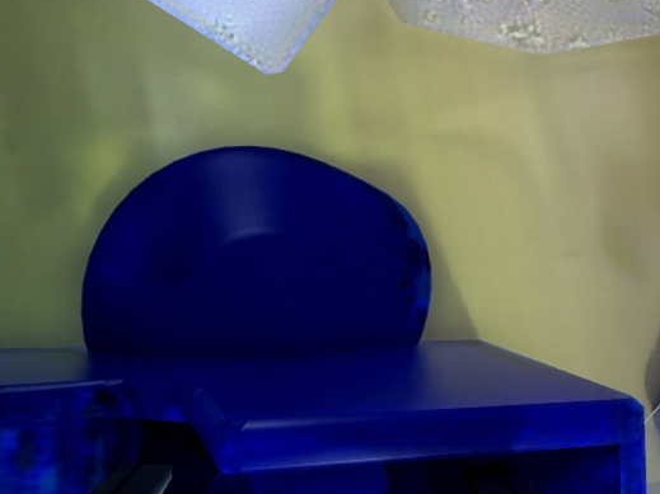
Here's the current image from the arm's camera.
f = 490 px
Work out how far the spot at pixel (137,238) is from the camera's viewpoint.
approximately 6.8 in

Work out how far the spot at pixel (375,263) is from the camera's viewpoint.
approximately 7.4 in

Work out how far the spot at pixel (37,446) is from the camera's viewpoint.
approximately 5.2 in

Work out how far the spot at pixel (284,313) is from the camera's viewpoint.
approximately 6.8 in

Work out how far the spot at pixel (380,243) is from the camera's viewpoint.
approximately 7.5 in

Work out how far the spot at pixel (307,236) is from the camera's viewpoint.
approximately 7.0 in

